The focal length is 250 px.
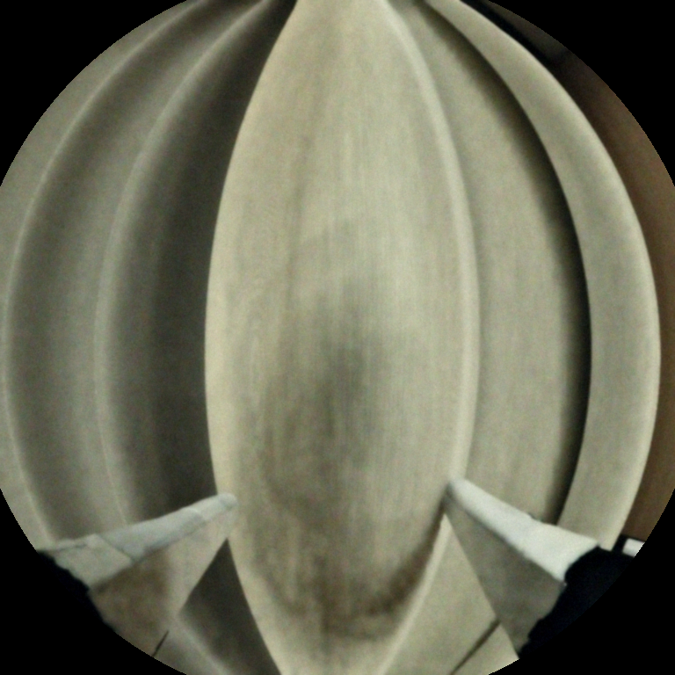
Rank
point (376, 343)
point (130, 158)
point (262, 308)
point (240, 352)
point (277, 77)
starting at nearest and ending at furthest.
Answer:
point (376, 343)
point (262, 308)
point (240, 352)
point (277, 77)
point (130, 158)

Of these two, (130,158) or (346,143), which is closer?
(346,143)

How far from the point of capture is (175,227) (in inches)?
7.06

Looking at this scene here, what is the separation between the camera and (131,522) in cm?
11.5

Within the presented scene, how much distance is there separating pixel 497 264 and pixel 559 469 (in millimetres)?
172

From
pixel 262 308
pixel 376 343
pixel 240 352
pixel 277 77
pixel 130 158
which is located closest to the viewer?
pixel 376 343

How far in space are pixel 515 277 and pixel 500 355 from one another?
64mm

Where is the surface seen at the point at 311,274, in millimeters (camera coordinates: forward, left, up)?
(68, 7, 17)

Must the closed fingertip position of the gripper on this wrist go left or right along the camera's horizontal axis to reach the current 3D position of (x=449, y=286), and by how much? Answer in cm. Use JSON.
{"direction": "right", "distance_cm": 3.0}

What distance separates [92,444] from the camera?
183mm

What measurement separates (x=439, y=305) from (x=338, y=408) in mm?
37

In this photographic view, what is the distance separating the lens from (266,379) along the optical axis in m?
0.086

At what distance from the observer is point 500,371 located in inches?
6.64

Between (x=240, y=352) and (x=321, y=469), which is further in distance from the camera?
(x=240, y=352)

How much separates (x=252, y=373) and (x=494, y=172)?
0.844 feet

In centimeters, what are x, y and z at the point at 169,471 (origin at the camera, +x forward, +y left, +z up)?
(16.5, 14.6, -11.6)

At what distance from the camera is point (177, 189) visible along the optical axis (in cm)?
17.2

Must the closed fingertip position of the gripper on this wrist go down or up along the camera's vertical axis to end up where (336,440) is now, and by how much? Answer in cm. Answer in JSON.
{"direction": "up", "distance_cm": 3.3}

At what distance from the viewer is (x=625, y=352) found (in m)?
0.085

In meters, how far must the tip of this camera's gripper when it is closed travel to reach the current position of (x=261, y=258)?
0.102

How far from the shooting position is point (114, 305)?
12.9 centimetres

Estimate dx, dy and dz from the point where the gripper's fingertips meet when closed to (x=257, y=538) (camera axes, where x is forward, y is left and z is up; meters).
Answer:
(0.038, 0.047, -0.055)

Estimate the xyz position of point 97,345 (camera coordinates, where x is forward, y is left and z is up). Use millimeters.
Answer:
(122, 167, -6)

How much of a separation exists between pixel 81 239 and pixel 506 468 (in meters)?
0.516

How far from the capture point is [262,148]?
0.129 metres

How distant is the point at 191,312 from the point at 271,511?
193 millimetres

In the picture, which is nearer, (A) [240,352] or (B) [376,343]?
(B) [376,343]
